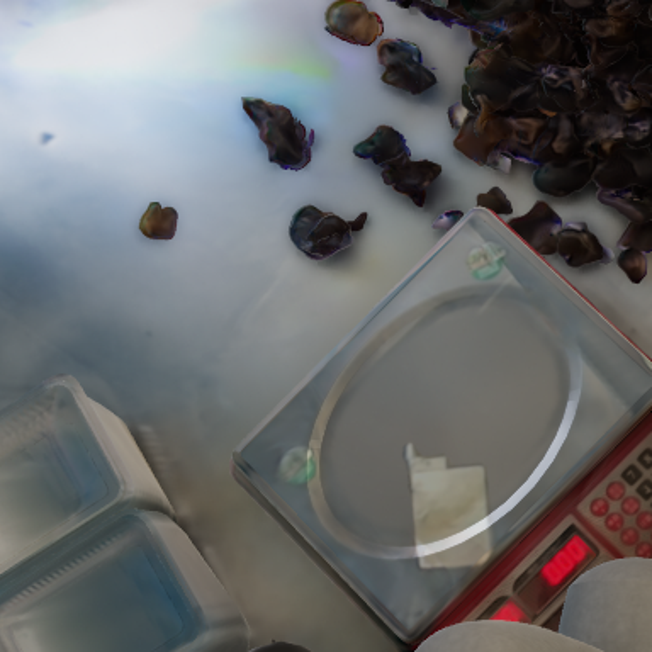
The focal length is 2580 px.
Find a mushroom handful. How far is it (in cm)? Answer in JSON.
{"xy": [615, 87], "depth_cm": 213.9}
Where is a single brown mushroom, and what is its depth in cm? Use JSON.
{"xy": [165, 228], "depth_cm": 229.5}
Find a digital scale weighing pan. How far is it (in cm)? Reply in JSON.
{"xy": [420, 386], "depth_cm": 207.4}
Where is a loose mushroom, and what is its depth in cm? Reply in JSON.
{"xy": [281, 151], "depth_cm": 227.2}
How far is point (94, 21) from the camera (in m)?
2.375
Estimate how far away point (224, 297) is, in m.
2.265
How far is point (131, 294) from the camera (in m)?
2.294
